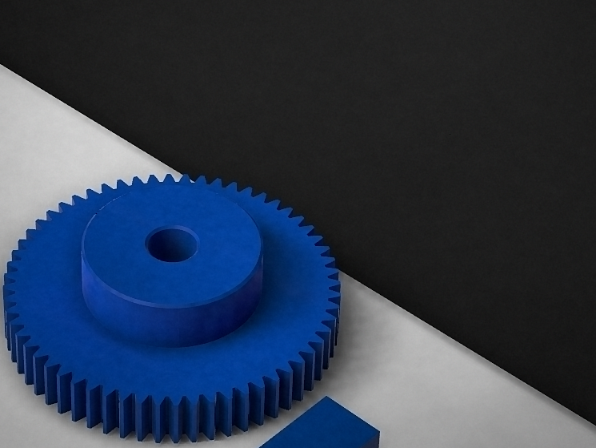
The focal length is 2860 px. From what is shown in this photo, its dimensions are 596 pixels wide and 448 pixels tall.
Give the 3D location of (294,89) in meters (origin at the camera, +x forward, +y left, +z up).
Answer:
(0.604, 0.001, 0.028)

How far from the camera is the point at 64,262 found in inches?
21.13

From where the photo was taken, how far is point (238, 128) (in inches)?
23.39

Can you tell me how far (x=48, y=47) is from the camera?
0.612 meters

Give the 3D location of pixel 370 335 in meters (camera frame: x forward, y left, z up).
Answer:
(0.539, -0.014, -0.021)

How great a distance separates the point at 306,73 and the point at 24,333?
0.113 meters

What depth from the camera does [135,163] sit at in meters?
0.574

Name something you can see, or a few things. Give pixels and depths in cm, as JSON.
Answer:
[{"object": "large blue gear", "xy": [180, 348], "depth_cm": 52.1}]

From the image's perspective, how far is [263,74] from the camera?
0.608 m

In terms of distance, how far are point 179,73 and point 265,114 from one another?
0.022 meters

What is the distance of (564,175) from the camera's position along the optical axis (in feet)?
1.924

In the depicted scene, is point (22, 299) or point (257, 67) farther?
point (257, 67)

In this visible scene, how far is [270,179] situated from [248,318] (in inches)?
2.42

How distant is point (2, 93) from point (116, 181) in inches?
1.43

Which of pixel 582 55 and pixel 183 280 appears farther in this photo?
pixel 582 55

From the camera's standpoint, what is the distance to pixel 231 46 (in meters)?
0.614

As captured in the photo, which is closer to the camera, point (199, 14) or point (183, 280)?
point (183, 280)

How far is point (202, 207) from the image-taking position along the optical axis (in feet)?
1.752
